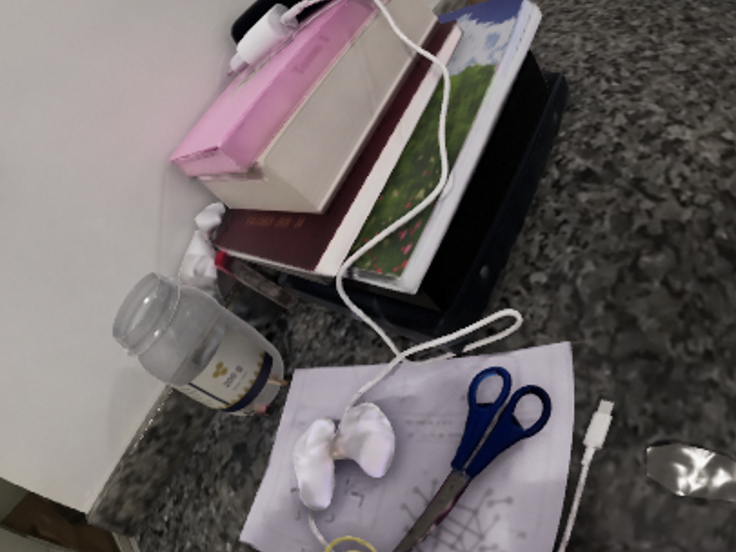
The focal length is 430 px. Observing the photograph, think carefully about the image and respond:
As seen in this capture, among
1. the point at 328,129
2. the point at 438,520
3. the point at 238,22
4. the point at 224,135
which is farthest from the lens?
the point at 238,22

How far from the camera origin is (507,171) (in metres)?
0.288

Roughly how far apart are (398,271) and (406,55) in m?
0.173

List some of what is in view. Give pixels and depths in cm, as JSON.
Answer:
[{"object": "picture cover book", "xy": [406, 246], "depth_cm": 23.8}, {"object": "thick book", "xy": [308, 171], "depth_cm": 25.3}, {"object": "crumpled white tissue", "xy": [195, 271], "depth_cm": 34.8}, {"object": "black laptop", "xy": [522, 197], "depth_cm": 29.0}, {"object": "paper sheet", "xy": [431, 411], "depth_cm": 26.0}, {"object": "clear jar", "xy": [175, 325], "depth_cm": 27.7}]

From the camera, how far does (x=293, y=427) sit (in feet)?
1.034

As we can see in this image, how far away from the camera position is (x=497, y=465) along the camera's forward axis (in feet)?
0.706

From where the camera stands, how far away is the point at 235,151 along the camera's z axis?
0.232 m

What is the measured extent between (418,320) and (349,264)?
61 mm

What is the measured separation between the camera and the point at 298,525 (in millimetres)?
258

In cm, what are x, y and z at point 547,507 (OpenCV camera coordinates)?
(9.4, 11.7, 18.5)

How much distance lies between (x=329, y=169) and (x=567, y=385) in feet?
0.626

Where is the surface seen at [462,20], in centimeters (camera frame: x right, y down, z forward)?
(9.0, -22.3, 33.1)

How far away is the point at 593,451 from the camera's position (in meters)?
0.185

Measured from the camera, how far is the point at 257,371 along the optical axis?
1.061ft

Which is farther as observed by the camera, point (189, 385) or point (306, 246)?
point (189, 385)

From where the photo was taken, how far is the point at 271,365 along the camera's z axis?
0.340 m

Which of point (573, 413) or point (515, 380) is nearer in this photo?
point (573, 413)

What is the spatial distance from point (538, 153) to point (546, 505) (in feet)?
0.782
